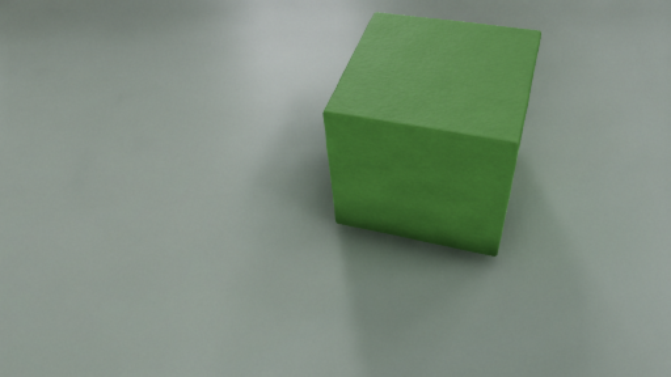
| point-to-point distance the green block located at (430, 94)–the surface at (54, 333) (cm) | 8.6 |
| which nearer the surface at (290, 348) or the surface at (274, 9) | surface at (290, 348) |
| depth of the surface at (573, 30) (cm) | 17.5 |
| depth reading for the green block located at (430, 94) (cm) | 11.2 |
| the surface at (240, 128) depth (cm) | 15.8 |
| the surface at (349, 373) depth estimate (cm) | 11.1 |
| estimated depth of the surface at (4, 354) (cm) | 11.9 |
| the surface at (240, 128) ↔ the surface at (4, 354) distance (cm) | 7.3 |
